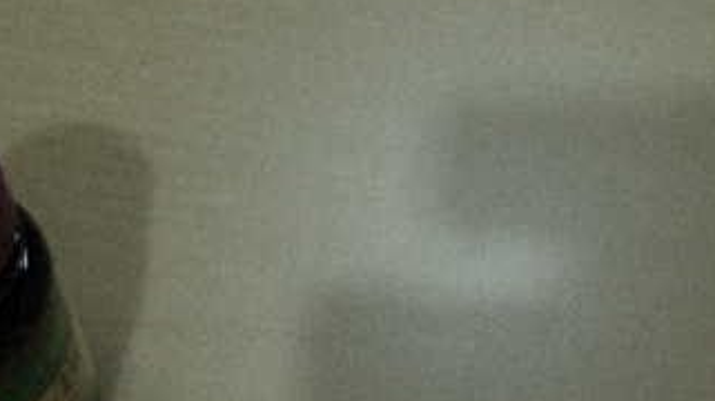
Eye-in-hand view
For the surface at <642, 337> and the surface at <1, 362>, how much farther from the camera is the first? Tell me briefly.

About 2.8 in further away.

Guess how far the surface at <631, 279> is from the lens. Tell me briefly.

Close to 15.4 in.

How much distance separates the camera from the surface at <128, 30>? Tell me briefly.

Approximately 17.1 in.

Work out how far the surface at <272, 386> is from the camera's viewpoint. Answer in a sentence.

The depth is 14.9 in.

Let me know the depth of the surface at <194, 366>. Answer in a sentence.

I'd estimate 15.0 in.

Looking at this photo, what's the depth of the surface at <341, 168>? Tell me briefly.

Somewhere near 16.2 in.

